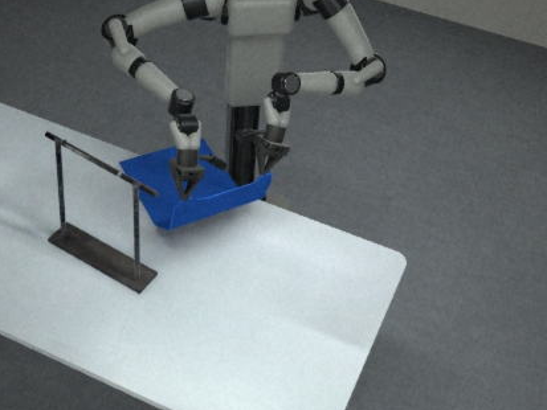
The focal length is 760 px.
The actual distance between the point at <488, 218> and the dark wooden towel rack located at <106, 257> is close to 6.4 feet.
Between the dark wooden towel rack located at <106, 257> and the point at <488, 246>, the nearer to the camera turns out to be the dark wooden towel rack located at <106, 257>.
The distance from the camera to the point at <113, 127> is 12.2 feet.
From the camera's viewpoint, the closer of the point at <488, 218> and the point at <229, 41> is the point at <229, 41>.
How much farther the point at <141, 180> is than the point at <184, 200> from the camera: 1.2 feet.
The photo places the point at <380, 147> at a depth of 12.4 feet.
